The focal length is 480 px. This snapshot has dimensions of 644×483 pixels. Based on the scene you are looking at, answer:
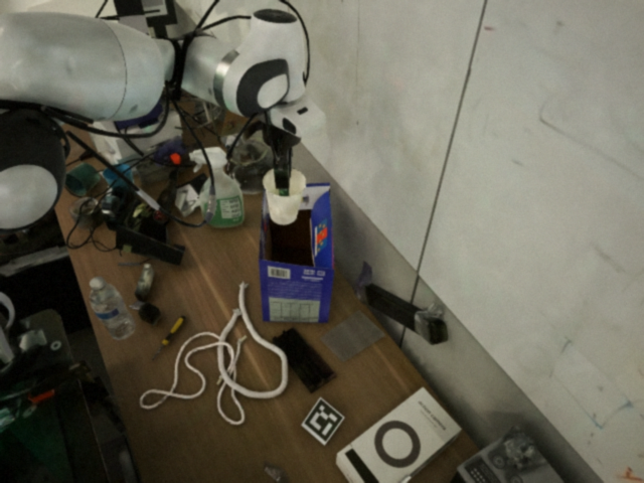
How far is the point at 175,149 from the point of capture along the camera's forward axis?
4.928 ft

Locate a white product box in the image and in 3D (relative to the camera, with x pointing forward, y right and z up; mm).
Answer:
(371, 460), at (913, 95, -416)

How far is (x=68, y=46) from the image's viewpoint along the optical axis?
460 mm

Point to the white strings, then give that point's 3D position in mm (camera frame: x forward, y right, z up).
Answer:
(230, 366), at (1084, -205, -282)

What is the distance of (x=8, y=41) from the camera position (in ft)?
1.420

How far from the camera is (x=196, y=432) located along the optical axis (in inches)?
39.49

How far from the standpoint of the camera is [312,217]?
46.57 inches

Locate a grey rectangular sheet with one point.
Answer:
(340, 337)

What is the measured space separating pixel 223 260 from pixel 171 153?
16.59 inches

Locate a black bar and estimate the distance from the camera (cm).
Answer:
(394, 309), 108.2 cm

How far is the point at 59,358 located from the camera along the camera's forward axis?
91.8 centimetres

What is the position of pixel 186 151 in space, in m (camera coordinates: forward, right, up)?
(1.525, -0.429, 0.286)

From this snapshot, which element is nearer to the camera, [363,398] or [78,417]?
[78,417]

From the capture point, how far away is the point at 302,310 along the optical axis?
1.142 meters

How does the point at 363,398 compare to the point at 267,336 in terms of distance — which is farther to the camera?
the point at 267,336

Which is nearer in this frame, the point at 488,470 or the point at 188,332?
the point at 488,470

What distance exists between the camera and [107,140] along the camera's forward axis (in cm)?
152.1

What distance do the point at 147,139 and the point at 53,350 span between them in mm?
770

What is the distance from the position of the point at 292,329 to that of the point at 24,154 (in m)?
0.820

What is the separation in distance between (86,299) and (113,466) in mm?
525

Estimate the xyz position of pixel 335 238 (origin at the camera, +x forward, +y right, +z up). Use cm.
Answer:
(133.6, 3.8, 0.7)
